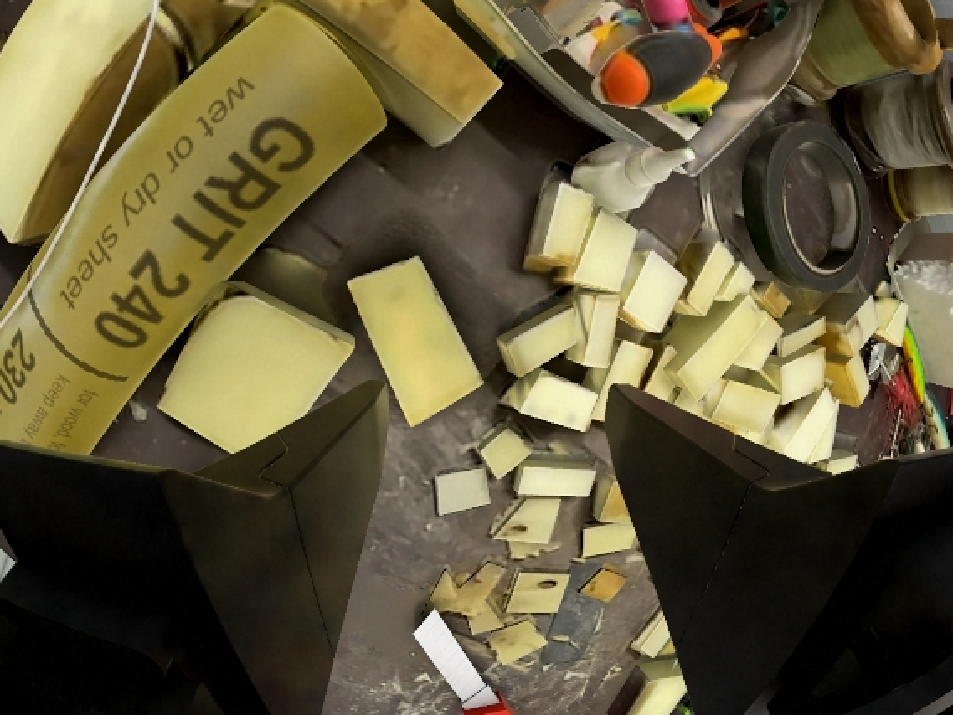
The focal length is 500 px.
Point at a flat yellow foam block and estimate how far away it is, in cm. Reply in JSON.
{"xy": [386, 298], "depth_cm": 20.7}
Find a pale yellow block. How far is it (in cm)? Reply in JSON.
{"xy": [724, 320], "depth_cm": 22.7}
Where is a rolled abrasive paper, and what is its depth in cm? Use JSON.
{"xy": [228, 174], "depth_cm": 14.6}
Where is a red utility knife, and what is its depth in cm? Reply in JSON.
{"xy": [443, 652], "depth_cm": 24.1}
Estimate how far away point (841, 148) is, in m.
0.248
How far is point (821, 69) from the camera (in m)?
0.228
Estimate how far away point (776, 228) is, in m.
0.243
